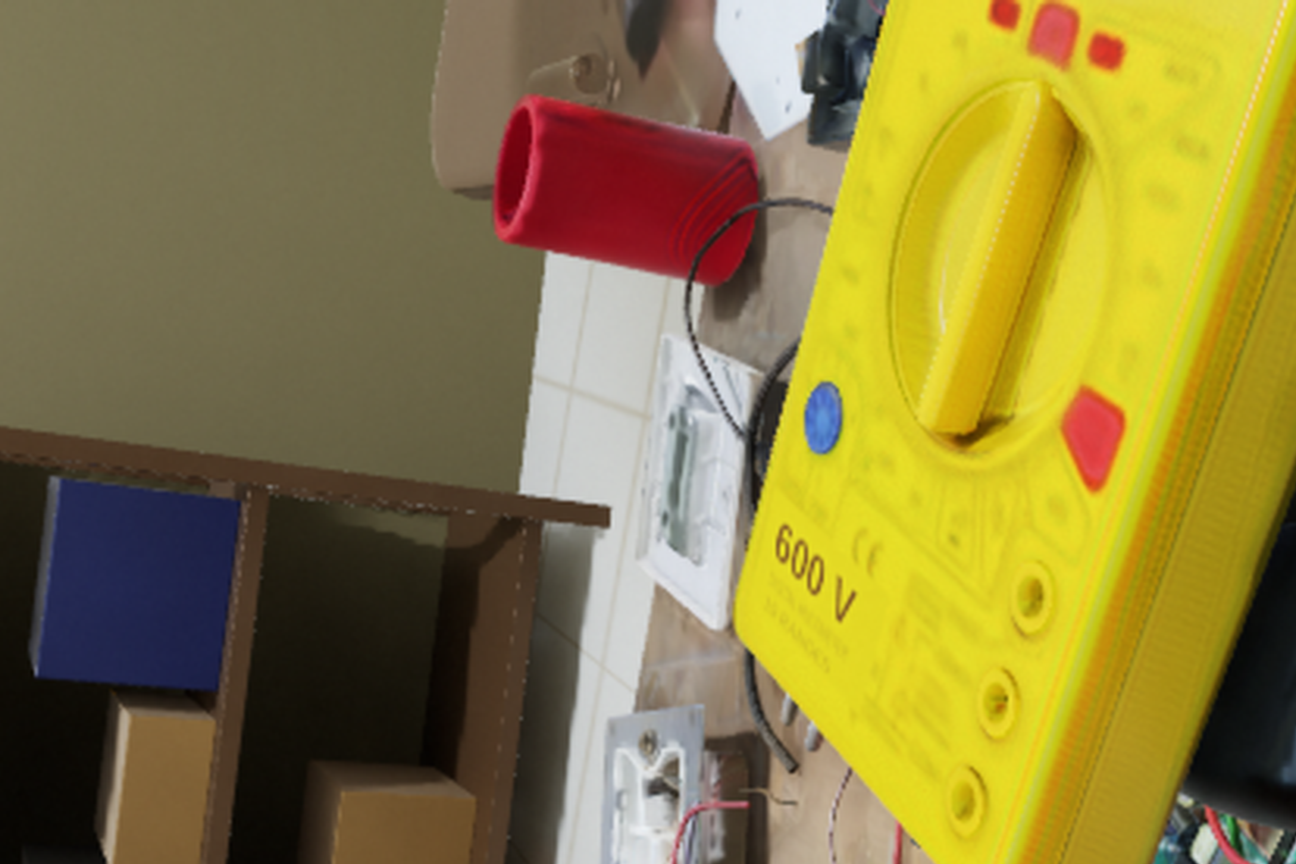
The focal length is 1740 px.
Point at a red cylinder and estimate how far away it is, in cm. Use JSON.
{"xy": [543, 201], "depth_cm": 59.5}
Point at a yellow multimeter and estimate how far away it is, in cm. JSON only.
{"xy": [984, 518], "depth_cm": 19.8}
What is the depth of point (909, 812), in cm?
20.8
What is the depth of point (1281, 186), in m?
0.17
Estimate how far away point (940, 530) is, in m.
0.20
